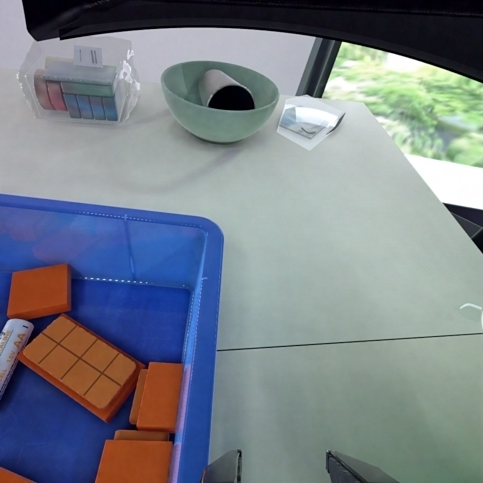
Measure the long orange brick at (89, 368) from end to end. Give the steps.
Real span ~ 6.3 cm
Opposite edges: (40, 333), (128, 396)
Apparent span = sqrt((128 - 40)**2 + (396 - 333)**2) = 108 px
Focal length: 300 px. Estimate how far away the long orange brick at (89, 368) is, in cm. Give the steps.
Depth = focal length * real span / apparent span = 300 * 6.3 / 108 = 17.5 cm
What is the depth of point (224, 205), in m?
0.30
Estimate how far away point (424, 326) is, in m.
0.24
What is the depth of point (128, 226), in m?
0.19
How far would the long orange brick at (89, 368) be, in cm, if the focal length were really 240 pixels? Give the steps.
Depth = focal length * real span / apparent span = 240 * 6.3 / 108 = 14.0 cm
